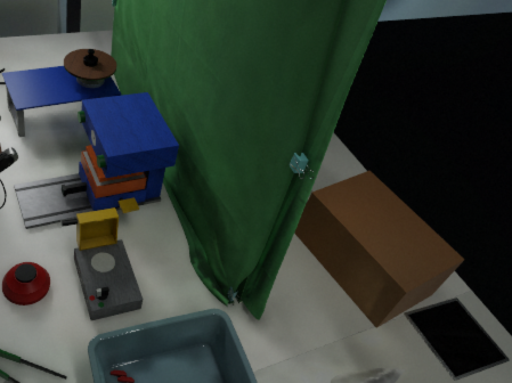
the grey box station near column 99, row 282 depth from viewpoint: 1191 millimeters.
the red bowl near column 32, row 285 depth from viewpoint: 1159 millimeters.
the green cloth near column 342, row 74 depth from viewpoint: 822 millimeters.
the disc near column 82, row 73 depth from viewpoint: 1509 millimeters.
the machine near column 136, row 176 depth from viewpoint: 1366 millimeters.
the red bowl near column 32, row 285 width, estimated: 103 millimeters.
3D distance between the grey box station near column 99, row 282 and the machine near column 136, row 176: 306 millimeters.
